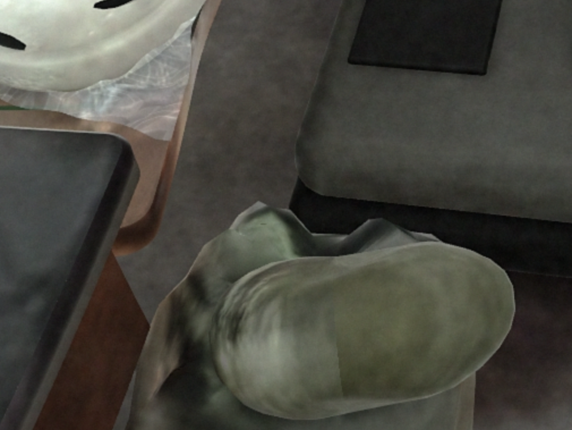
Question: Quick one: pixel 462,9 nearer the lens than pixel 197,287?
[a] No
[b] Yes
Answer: a

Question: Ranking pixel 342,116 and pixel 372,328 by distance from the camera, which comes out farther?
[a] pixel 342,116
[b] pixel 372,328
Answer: a

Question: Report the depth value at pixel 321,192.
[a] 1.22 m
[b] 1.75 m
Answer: b

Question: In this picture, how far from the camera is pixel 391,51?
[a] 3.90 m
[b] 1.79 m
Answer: b

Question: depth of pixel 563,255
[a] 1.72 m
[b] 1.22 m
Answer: a

